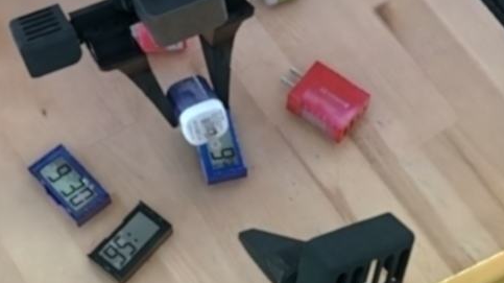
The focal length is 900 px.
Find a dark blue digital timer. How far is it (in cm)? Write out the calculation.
Pixel: (84, 188)
Edge pixels: (42, 155), (96, 214)
Size in the image = √((96 − 42)² + (214 − 155)²) = 80 px
True size ≈ 6.3 cm
Distance = focal length × true size ÷ size in the image = 900 × 6.3 ÷ 80 = 70.9 cm
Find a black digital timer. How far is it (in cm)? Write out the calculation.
Pixel: (130, 245)
Edge pixels: (102, 273), (158, 213)
Size in the image = √((158 − 102)² + (273 − 213)²) = 82 px
True size ≈ 6.2 cm
Distance = focal length × true size ÷ size in the image = 900 × 6.2 ÷ 82 = 68.0 cm
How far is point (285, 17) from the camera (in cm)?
79.2
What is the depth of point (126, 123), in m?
0.739
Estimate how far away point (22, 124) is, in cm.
72.9
